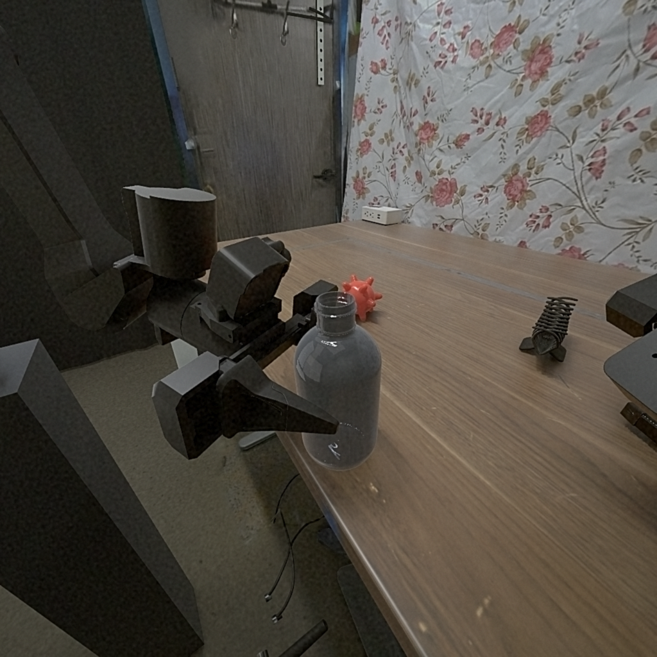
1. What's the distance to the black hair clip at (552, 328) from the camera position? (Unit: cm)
31.3 centimeters
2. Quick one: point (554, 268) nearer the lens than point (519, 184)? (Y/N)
Y
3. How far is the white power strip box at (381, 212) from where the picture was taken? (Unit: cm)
101.7 centimeters
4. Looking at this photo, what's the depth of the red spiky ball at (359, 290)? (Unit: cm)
42.8 centimeters
